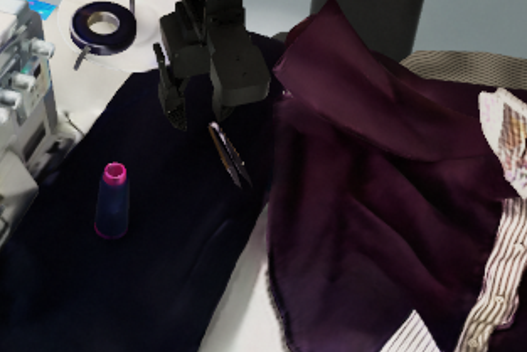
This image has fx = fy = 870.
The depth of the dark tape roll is 1100 mm.
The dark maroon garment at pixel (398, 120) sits 1088 mm from the camera.
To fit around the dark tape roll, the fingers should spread 85 mm.
